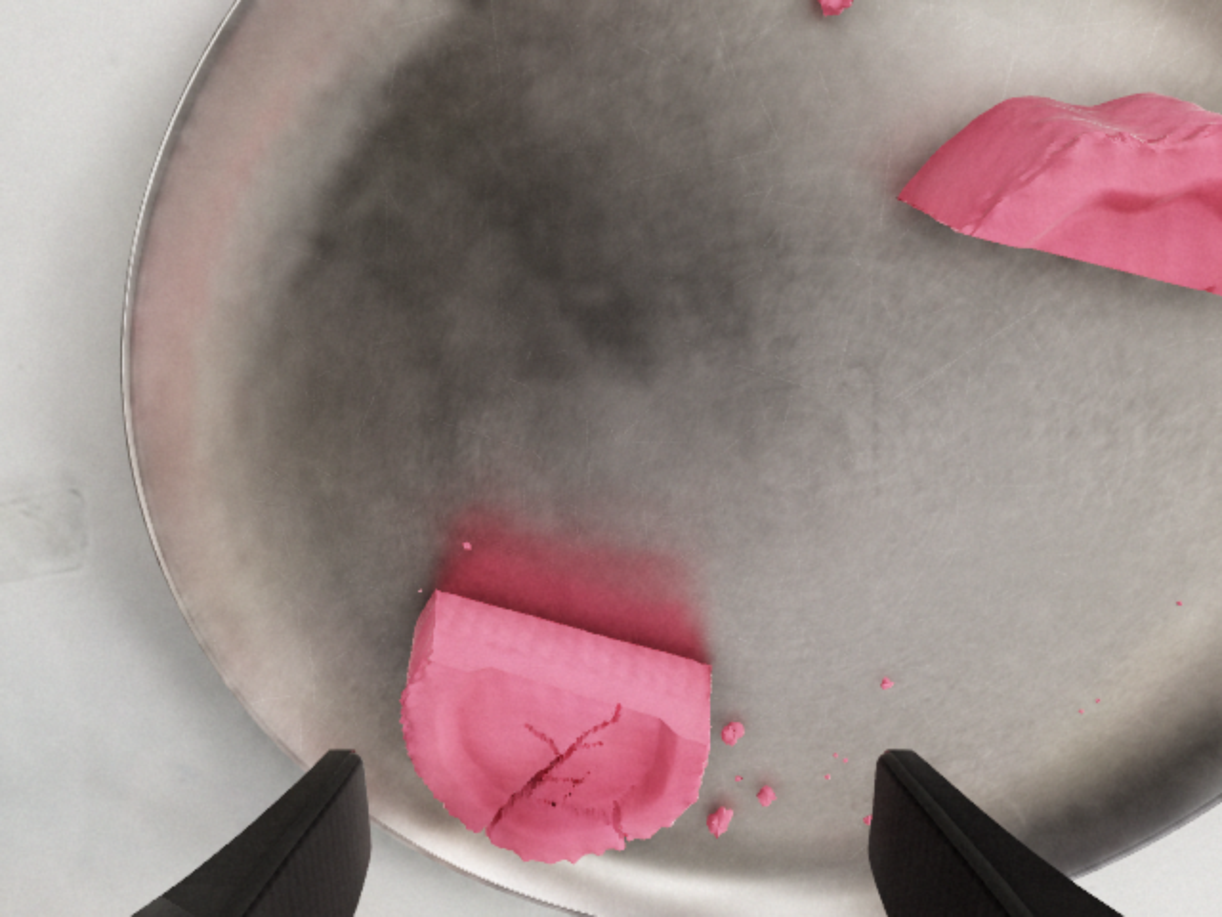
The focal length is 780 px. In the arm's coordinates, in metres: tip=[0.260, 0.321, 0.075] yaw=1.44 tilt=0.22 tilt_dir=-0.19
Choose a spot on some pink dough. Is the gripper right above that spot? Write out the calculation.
Pink dough: at (1018, 180)
Spot straight below the gripper: (622, 603)
Offset right in the picture ≈ 0.058 m
Offset up in the picture ≈ 0.097 m
Picture right, in the arm's axes = (cos(yaw), sin(yaw)) = (cos(1.44), sin(1.44)) = (0.130, 0.991)
Picture up, in the arm's axes = (-sin(yaw), cos(yaw)) = (-0.991, 0.130)
Move = offset right * picture right + offset up * picture up = 0.058 * (0.130, 0.991) + 0.097 * (-0.991, 0.130) = (-0.089, 0.070) m
Target = tip + move = (0.260, 0.321) + (-0.089, 0.070) = (0.171, 0.391) m
Length of the move = sqrt((-0.089)^2 + 0.070^2) = 0.113 m
Lined up (within 0.02 m)? 0.113 >= 0.02, so no
